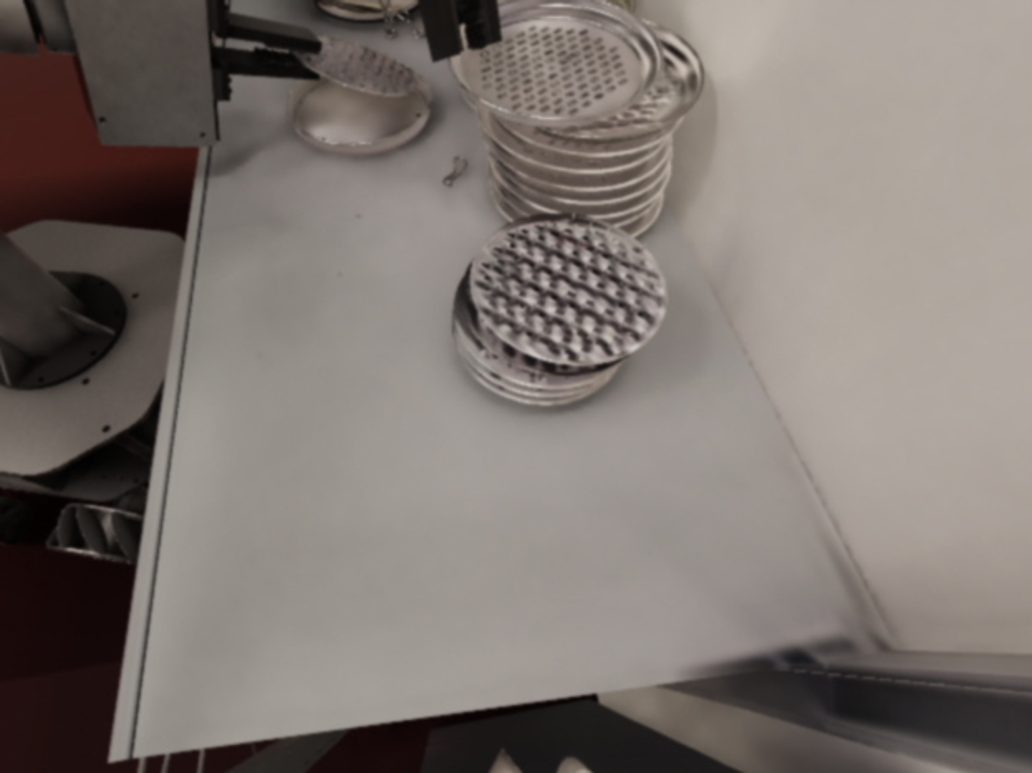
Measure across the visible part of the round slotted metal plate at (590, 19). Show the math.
Actual size ≈ 15.3 cm
Edges: (448, 63), (663, 63)
Size in the image = 663 - 448 = 215 px
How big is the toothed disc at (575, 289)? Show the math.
Actual size ≈ 11.9 cm
Edges: (470, 289), (665, 289)
Size in the image = 665 - 470 = 195 px
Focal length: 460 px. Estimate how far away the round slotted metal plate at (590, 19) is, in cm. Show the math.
Depth = focal length × actual size / size in the image = 460 × 15.3 / 215 = 32.7 cm
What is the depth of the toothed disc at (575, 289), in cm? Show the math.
Depth = focal length × actual size / size in the image = 460 × 11.9 / 195 = 28.1 cm
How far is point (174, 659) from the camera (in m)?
0.249
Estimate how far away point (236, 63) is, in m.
0.366
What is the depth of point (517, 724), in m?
0.741
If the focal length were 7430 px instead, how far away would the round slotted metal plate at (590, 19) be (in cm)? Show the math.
Depth = focal length × actual size / size in the image = 7430 × 15.3 / 215 = 528.7 cm
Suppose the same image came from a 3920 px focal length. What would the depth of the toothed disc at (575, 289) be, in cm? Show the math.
Depth = focal length × actual size / size in the image = 3920 × 11.9 / 195 = 239.2 cm
